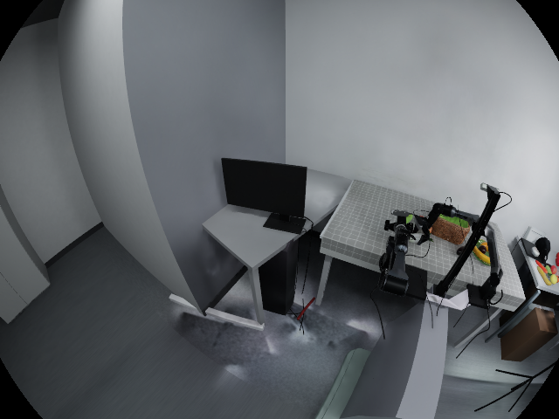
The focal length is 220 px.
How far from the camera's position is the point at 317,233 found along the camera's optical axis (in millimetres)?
2224

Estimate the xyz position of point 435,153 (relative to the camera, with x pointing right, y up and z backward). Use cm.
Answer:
(114.1, 41.2, -127.6)

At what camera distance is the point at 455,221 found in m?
1.107

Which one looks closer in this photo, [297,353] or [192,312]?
[297,353]

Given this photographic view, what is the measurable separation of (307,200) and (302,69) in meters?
1.042

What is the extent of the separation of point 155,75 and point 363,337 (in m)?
1.987

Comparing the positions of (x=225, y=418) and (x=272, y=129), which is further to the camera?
(x=272, y=129)

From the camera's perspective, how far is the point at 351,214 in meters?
1.322

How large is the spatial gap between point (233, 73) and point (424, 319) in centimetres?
160.8

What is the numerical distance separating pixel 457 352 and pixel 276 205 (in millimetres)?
1820

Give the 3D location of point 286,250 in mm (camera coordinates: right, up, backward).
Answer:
(34, -217, -1126)

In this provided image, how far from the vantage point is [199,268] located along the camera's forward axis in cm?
133.0

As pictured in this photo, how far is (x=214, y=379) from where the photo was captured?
107.6 cm

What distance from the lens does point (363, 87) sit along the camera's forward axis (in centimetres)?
132.5

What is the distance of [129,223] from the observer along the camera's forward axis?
54.14 inches

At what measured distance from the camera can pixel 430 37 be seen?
876 mm

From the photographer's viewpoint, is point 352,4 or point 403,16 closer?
point 403,16
